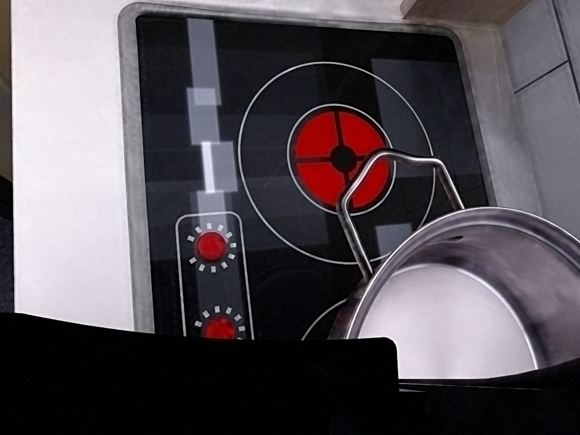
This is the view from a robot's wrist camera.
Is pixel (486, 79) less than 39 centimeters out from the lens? yes
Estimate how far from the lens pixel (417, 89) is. Its depth is about 21.0 centimeters.
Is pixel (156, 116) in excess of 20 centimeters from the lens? no
